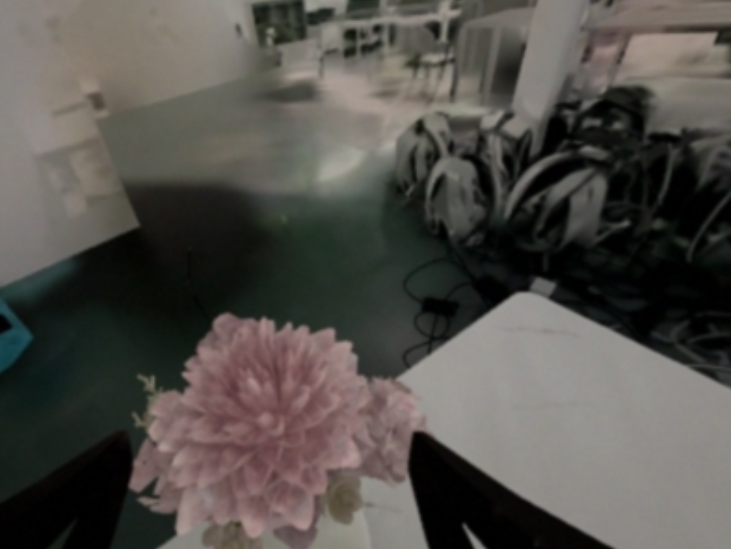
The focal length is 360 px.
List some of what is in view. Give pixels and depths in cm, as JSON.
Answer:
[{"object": "pink artificial flower bouquet", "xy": [272, 451], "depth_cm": 10.4}]

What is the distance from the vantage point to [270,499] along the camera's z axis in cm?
9.3

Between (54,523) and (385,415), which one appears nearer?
(54,523)

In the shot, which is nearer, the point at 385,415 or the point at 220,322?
the point at 220,322

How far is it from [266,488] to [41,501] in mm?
57

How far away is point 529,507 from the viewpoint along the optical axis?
0.239 feet

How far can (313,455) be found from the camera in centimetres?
10.5

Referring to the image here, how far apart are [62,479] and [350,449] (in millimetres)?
72

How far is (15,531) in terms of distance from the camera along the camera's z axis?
4.5 centimetres

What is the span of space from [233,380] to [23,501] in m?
0.062

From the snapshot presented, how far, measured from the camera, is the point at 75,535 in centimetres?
6.7

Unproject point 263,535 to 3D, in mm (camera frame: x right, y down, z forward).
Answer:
(-58, 139, 178)

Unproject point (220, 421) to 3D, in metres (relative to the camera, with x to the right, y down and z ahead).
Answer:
(-0.050, 0.049, 0.107)

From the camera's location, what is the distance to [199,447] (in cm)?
10.1

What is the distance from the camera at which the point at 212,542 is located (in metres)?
0.096

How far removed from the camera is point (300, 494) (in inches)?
3.91

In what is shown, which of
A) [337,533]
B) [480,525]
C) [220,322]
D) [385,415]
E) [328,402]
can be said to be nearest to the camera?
[480,525]
